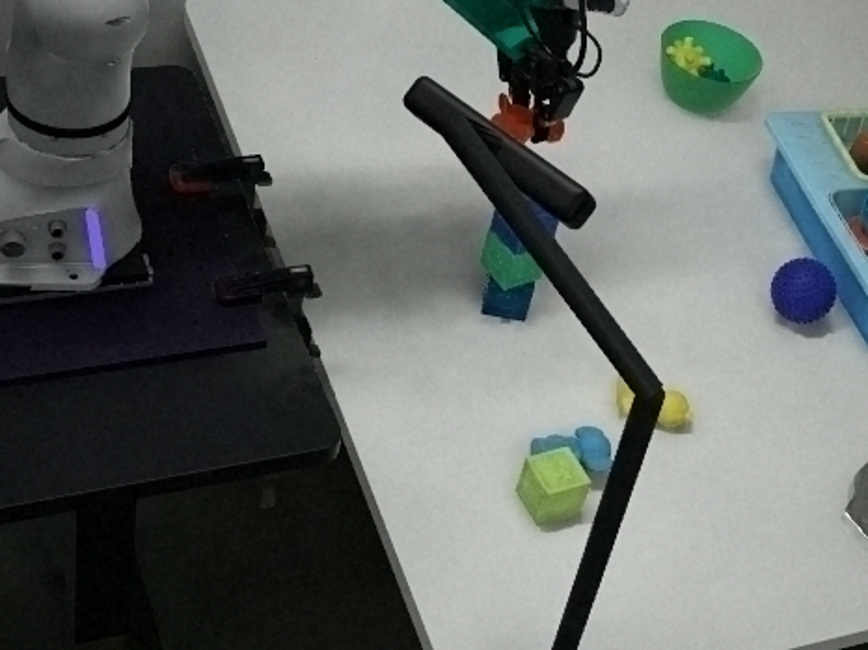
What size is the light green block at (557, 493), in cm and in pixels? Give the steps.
Physical span ≈ 8.1 cm
Edges: (534, 454), (571, 516)
Span in the image = √((571 - 534)² + (516 - 454)²) = 72 px
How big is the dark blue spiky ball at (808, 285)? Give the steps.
Physical span ≈ 8.2 cm
Edges: (780, 313), (827, 267)
Span in the image = √((827 - 780)² + (313 - 267)²) = 66 px
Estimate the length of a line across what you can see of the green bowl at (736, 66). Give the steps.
Physical span ≈ 14.6 cm
Edges: (661, 46), (747, 89)
Span in the image = √((747 - 661)² + (89 - 46)²) = 96 px
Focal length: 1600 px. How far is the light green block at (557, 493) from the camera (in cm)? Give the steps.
Distance from the camera = focal length × physical span / span in the image = 1600 × 8.1 / 72 = 180.0 cm
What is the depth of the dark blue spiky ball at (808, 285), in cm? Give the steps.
Distance from the camera = focal length × physical span / span in the image = 1600 × 8.2 / 66 = 198.8 cm
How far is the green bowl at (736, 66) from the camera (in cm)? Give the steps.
Distance from the camera = focal length × physical span / span in the image = 1600 × 14.6 / 96 = 243.3 cm
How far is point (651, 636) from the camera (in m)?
1.648
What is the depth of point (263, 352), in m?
1.631
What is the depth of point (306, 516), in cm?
256.7
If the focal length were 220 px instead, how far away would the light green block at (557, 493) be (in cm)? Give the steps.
Distance from the camera = focal length × physical span / span in the image = 220 × 8.1 / 72 = 24.8 cm
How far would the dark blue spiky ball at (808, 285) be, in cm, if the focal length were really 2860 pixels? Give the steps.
Distance from the camera = focal length × physical span / span in the image = 2860 × 8.2 / 66 = 355.3 cm
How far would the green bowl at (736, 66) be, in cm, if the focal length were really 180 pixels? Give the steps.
Distance from the camera = focal length × physical span / span in the image = 180 × 14.6 / 96 = 27.4 cm
